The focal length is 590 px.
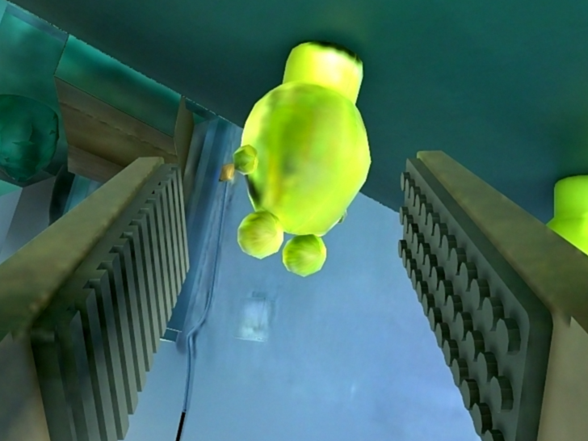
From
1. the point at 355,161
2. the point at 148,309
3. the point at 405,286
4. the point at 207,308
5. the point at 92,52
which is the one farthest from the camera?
the point at 207,308

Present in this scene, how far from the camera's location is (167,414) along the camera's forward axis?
160.1 centimetres

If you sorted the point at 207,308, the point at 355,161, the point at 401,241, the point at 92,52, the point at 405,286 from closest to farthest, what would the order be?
the point at 401,241 < the point at 355,161 < the point at 405,286 < the point at 92,52 < the point at 207,308

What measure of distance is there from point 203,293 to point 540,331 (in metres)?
1.654

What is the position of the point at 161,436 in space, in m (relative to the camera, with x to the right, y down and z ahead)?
(-0.353, 0.577, 1.587)

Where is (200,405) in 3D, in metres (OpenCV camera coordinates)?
(-0.237, 0.471, 1.510)

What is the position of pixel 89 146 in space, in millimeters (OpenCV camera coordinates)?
(-619, -224, 1798)

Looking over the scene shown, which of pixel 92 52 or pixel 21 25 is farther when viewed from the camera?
pixel 21 25

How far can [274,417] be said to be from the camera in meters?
1.307

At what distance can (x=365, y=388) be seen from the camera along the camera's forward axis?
1.152 meters

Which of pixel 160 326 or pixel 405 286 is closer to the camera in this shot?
pixel 160 326

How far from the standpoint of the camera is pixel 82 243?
6.3 centimetres

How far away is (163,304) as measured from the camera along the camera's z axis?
8.4 centimetres

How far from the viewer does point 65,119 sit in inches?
64.08

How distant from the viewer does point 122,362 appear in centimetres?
6.5

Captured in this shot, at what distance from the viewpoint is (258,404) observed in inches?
53.39

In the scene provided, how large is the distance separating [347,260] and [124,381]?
124.6cm

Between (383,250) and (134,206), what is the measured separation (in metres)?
1.180

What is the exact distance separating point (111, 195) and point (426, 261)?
4.4 cm

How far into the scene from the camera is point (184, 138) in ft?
6.063

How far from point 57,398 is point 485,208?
5.0 cm

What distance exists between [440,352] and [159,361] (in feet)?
3.091

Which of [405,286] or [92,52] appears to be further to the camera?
[92,52]
